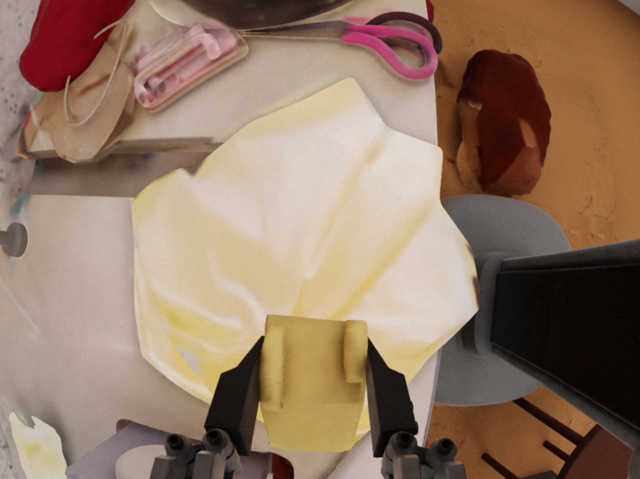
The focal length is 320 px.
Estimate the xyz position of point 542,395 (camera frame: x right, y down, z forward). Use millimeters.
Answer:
(824, 584, 875)

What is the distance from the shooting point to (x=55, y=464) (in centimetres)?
20.5

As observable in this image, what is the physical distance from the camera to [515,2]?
1.06m

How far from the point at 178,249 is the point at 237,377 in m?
0.16

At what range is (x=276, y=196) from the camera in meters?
0.24

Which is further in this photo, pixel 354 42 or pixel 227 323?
pixel 354 42

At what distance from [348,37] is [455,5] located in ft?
4.19

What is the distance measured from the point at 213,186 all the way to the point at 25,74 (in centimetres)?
27.6

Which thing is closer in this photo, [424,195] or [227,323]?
[227,323]

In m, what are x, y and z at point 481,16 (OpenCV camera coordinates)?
(0.716, -0.999, 1.038)

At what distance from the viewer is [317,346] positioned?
14.1 cm

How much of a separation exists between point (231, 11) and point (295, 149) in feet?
0.52

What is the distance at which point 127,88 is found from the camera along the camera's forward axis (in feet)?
0.84

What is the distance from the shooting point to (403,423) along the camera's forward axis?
0.09m

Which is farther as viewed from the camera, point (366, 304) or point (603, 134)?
point (603, 134)

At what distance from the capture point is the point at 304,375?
136 millimetres

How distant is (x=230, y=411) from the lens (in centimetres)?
9.6
